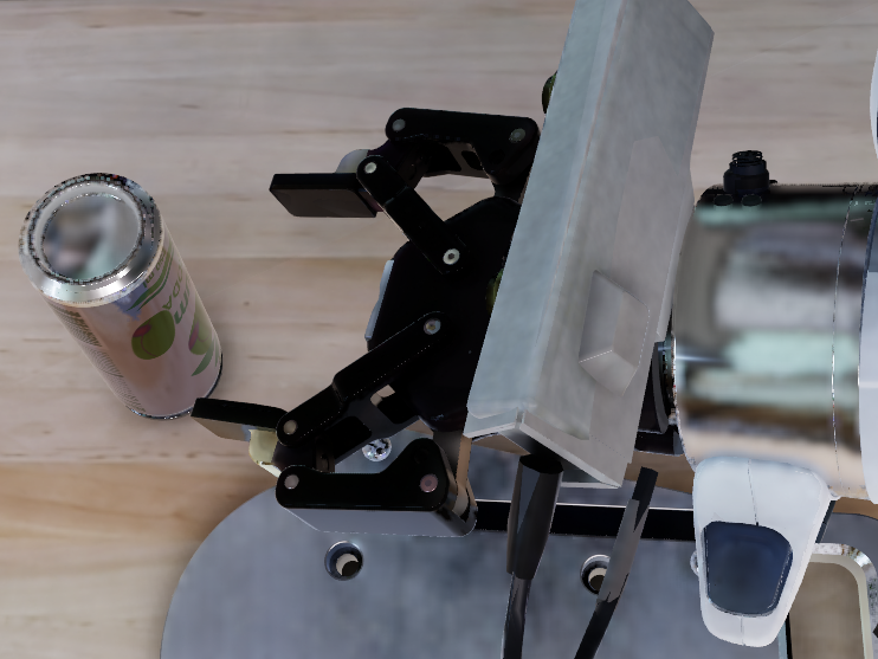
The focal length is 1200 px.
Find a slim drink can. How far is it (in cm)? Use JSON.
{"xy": [73, 264], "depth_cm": 43.2}
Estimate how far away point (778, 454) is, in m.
0.315
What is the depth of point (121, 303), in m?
0.427
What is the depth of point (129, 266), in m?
0.421
